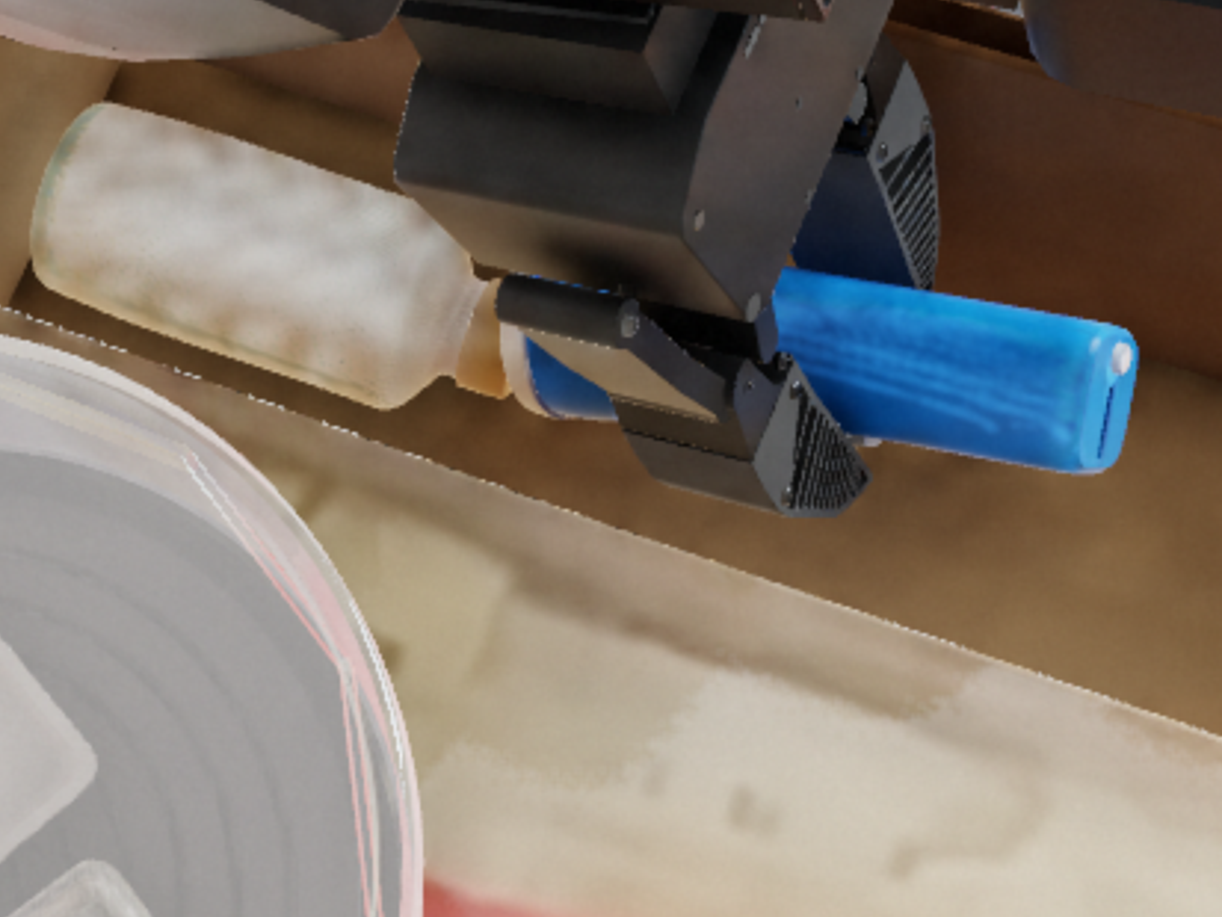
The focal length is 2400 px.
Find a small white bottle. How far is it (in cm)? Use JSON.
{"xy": [371, 312], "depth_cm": 55.4}
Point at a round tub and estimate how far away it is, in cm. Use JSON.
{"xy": [113, 424], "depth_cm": 29.3}
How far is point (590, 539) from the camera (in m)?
0.419
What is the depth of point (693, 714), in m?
0.407
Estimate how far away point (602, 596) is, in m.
0.415
